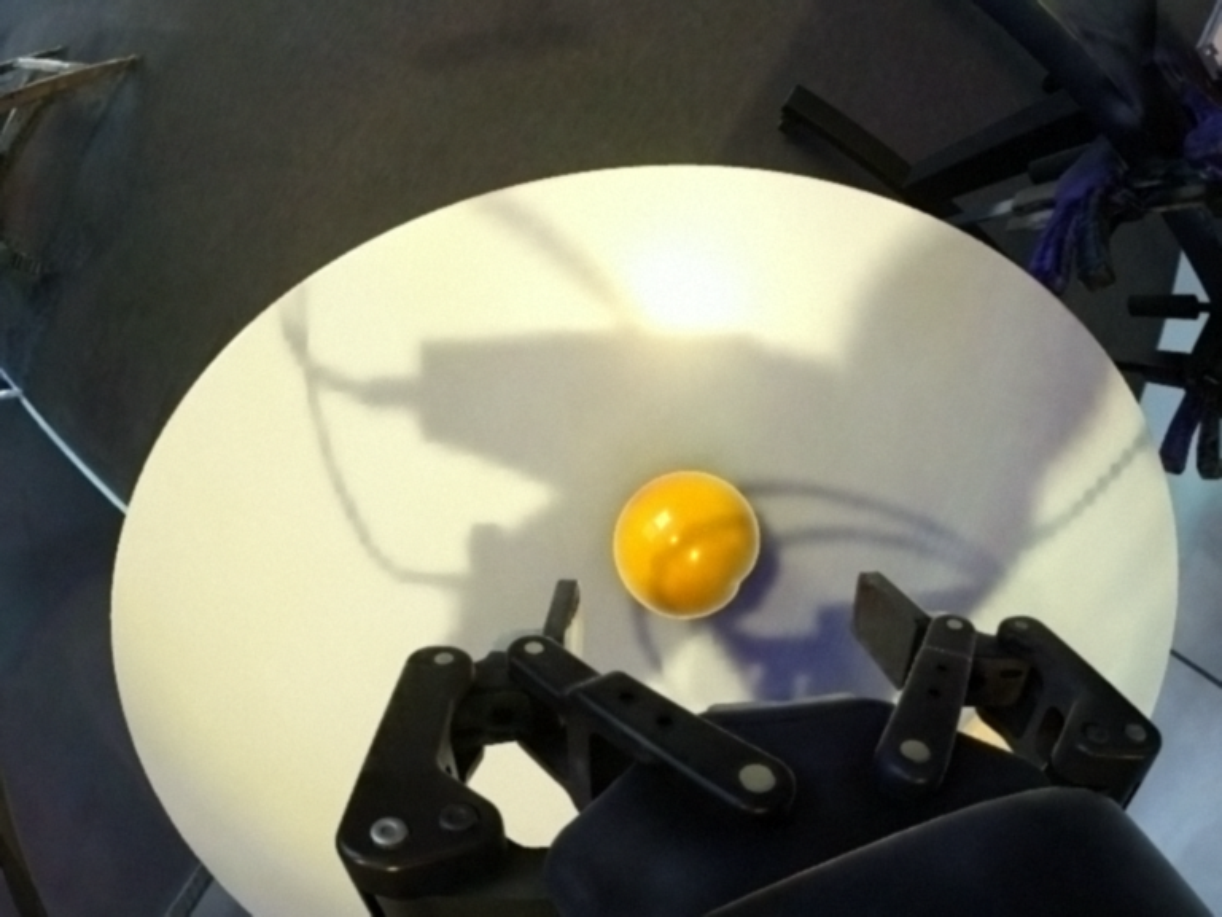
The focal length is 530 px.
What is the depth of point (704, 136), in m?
0.875
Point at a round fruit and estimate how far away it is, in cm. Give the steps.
Pixel: (675, 522)
Edges: (643, 604), (725, 482)
Apparent span = sqrt((725 - 643)^2 + (604 - 482)^2) = 147 px
Real span: about 5.8 cm
Distance = focal length * real span / apparent span = 530 * 5.8 / 147 = 20.9 cm
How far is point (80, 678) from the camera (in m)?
0.581
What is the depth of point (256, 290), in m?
0.928
